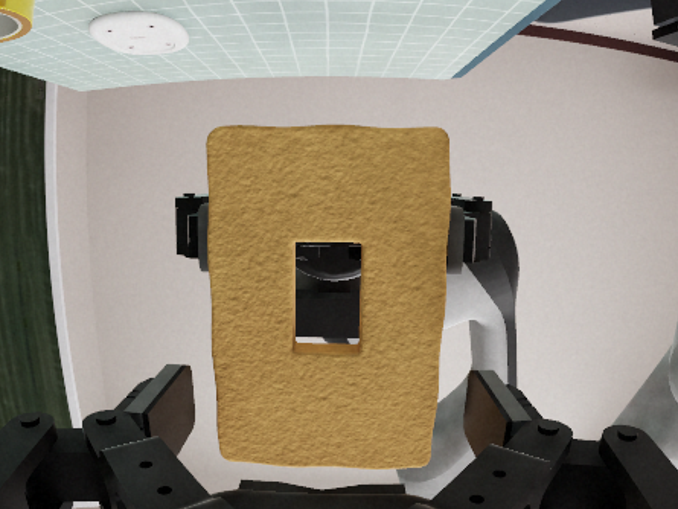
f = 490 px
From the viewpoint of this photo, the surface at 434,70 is 76.2 cm away.
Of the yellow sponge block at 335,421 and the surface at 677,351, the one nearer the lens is the yellow sponge block at 335,421.
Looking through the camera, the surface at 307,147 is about 14.1 cm away.
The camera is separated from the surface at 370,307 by 14.8 cm.
